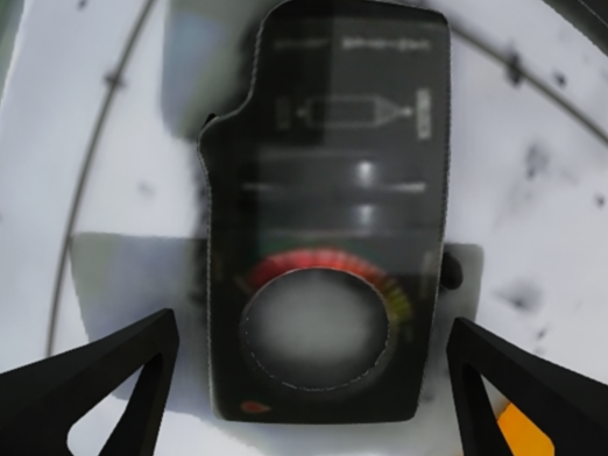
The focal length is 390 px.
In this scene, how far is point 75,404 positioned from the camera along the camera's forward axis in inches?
2.37

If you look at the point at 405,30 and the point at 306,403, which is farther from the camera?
the point at 306,403

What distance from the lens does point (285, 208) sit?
0.099 meters

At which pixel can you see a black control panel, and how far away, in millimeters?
(382,112), 92 millimeters

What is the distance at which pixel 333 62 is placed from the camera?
0.089 m

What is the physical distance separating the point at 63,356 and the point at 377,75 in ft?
0.322

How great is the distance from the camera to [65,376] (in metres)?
0.060

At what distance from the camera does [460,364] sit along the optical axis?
4.06 inches

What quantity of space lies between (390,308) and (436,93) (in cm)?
6.0

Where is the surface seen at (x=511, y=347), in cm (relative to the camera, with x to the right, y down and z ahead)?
(5.1, 2.9, 8.3)

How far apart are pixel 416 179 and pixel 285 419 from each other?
0.086m

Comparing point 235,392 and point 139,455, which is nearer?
point 139,455

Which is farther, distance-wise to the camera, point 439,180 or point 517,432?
point 517,432

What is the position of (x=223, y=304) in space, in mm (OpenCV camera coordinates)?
(-23, 22, 107)

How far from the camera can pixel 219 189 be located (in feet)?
0.322

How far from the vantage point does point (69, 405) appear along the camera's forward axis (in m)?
0.058

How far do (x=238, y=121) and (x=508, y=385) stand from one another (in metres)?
0.091

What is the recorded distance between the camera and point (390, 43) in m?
0.088
